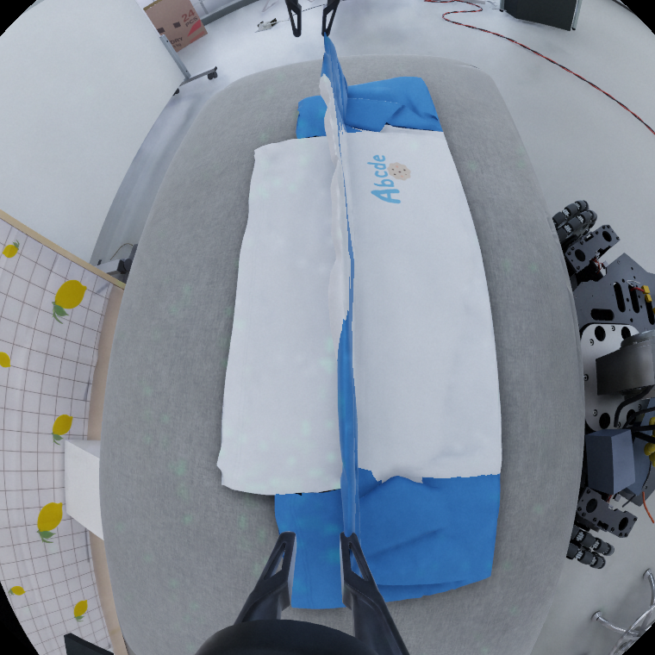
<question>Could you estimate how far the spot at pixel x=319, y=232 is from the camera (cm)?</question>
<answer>24.6 cm.</answer>
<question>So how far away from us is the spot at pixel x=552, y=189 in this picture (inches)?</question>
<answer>23.1 in.</answer>
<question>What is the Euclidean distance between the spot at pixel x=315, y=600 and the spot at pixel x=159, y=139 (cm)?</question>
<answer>154.7 cm.</answer>
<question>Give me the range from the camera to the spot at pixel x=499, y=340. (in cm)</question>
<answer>20.6 cm.</answer>
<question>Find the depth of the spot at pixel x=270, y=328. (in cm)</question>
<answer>22.7 cm.</answer>
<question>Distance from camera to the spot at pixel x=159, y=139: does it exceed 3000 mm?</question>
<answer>No.</answer>
